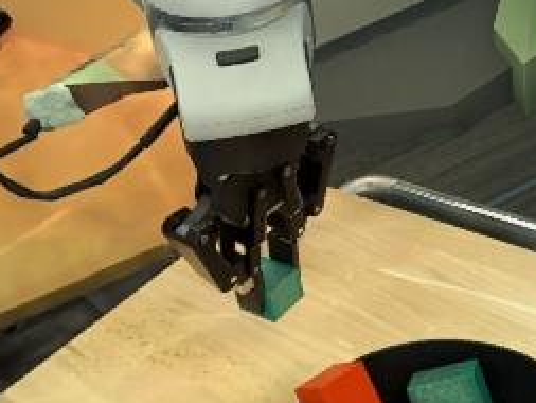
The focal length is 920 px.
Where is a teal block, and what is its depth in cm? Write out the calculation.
Position in the image: (282, 274)
Opposite edges: (282, 263), (282, 316)
Span in the image = 316 - 263 = 53 px
Actual span ~ 3.5 cm
Depth = focal length * actual span / span in the image = 920 * 3.5 / 53 = 60.8 cm
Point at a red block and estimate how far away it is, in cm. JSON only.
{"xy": [331, 391], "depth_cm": 49.8}
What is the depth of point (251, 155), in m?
0.502
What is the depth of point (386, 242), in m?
0.739
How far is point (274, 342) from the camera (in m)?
0.670
